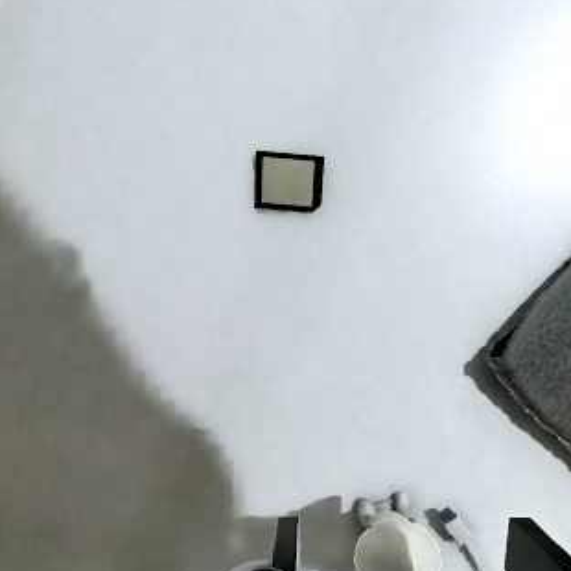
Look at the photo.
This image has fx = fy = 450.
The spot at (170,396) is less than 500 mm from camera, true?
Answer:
yep
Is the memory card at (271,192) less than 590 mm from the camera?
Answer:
yep
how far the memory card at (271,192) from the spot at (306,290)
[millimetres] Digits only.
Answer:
47
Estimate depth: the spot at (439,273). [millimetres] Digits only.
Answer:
236
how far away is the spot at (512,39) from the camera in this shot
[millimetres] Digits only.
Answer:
236
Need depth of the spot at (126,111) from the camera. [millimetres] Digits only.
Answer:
248
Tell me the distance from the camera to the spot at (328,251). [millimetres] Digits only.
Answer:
240
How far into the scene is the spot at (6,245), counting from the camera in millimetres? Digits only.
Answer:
251
